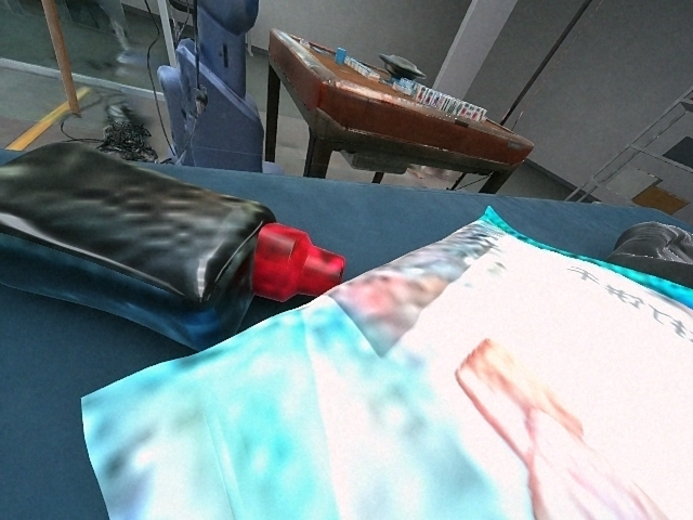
estimated depth of the surface at <536, 315> (cm): 6.7
camera depth of the dark bottle seen at <67, 221> (cm): 5.5
the surface at <442, 249> compared to the surface at <112, 310>, nearer: surface at <112, 310>
